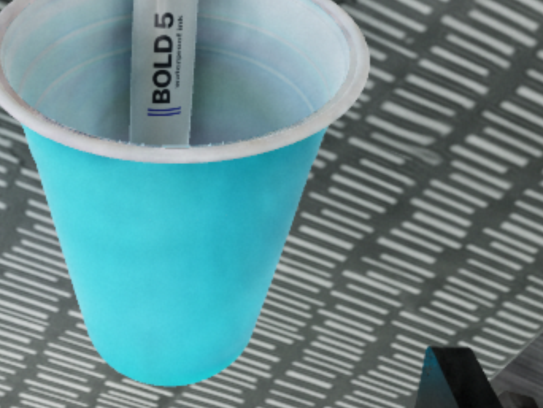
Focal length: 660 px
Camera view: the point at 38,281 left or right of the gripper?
left
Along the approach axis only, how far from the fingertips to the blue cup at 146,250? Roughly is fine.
about 0.03 metres
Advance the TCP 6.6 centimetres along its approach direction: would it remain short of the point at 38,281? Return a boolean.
true
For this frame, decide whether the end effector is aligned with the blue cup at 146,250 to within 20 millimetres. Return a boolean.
true
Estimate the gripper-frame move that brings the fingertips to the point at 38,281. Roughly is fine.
0.06 metres left; 0.08 metres down; 0.12 metres forward
